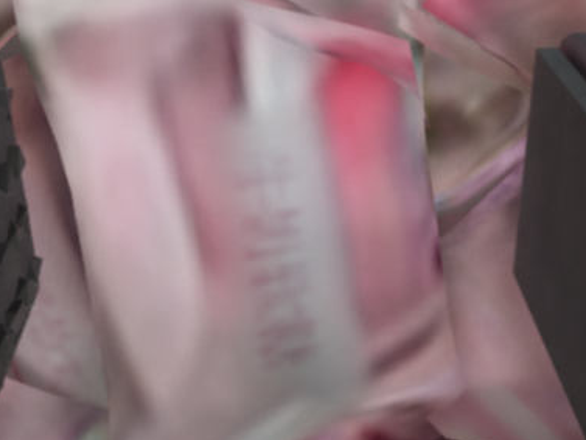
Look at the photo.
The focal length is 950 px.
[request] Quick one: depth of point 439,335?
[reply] Point 439,335 sits about 114 mm away.
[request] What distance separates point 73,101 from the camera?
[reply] Depth: 100 mm.
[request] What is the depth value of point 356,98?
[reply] Depth: 105 mm.
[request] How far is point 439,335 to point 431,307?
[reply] roughly 4 mm
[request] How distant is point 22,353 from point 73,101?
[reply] Looks like 38 mm.
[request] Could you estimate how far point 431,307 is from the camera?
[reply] That's 112 mm.
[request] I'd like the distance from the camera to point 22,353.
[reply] Maybe 121 mm.
